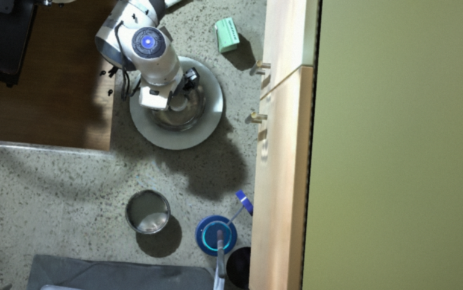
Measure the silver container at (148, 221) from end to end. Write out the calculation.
Physical span ≈ 10.5 cm
Endpoints: (148, 189), (148, 235)
Apparent span = 235 − 189 = 46 px
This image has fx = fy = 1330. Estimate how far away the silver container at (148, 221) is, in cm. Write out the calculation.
Depth = focal length × physical span ÷ apparent span = 1330 × 10.5 ÷ 46 = 303.6 cm
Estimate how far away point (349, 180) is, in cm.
184.1
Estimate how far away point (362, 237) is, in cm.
183.9
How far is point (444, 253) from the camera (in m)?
1.844
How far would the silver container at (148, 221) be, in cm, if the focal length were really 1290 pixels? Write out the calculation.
Depth = focal length × physical span ÷ apparent span = 1290 × 10.5 ÷ 46 = 294.5 cm
